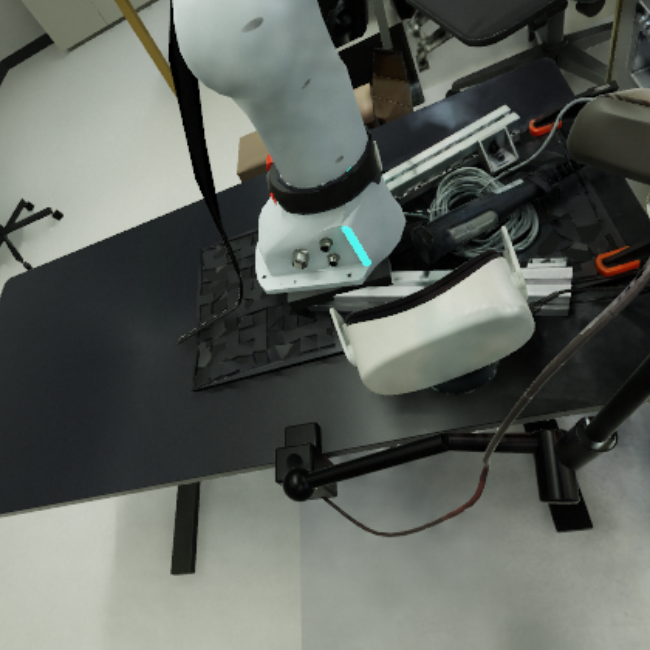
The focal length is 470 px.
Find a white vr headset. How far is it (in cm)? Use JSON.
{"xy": [469, 314], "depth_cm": 43.6}
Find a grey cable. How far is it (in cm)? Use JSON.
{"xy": [477, 184], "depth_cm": 67.4}
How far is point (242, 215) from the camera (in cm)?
90.1
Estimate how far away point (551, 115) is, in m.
0.663
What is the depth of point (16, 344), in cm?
102.2
